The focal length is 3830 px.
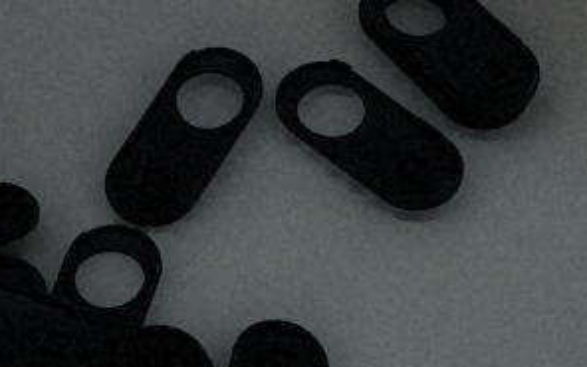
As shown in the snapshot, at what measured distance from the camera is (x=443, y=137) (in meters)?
0.565

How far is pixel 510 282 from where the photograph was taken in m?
0.557

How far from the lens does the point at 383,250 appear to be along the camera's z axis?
56.0 cm

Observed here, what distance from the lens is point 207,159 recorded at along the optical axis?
0.566 m

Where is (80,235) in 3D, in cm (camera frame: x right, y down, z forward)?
(-3.1, 0.7, 55.7)

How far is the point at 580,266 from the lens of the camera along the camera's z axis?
55.8 cm

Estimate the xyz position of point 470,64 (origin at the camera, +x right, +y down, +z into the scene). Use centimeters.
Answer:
(2.7, -1.8, 57.3)

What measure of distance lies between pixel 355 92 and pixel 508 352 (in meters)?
0.050

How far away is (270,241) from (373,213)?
0.052 ft

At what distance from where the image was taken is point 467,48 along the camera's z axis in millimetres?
575

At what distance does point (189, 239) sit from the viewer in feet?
1.843

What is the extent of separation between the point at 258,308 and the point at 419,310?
0.91 inches

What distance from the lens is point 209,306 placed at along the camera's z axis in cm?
55.5
